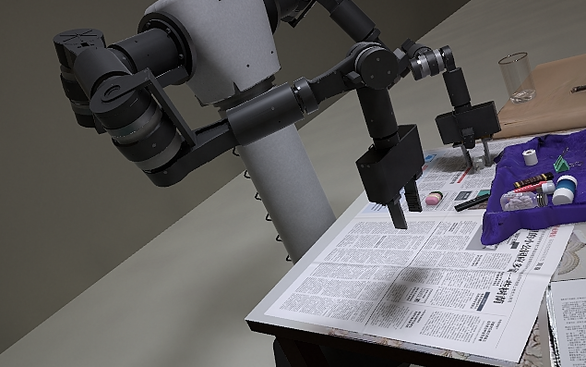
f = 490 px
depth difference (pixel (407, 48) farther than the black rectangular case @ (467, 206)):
1.2 ft
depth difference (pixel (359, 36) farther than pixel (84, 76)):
2.3 ft
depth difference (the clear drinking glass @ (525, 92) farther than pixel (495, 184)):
1.1 ft
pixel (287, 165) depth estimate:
4.4 ft
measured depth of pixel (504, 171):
3.8 ft
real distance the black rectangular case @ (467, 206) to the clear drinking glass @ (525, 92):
1.7 ft
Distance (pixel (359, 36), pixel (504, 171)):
2.1 ft
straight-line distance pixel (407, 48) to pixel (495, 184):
1.9 ft
